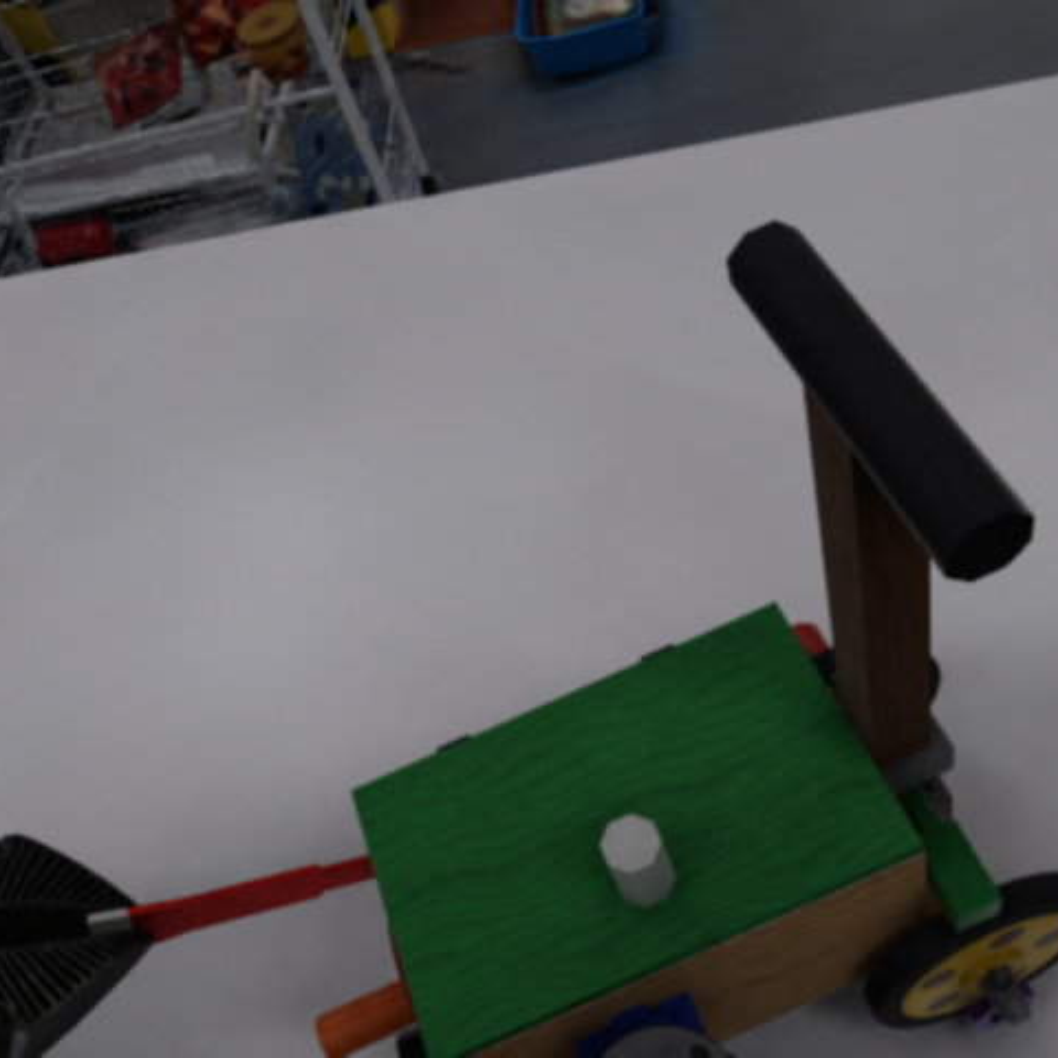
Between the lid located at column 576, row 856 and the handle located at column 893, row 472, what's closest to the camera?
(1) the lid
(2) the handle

2

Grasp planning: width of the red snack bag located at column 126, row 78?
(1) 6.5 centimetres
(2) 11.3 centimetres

2

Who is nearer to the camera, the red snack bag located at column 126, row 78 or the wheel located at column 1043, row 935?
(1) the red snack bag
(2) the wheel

2

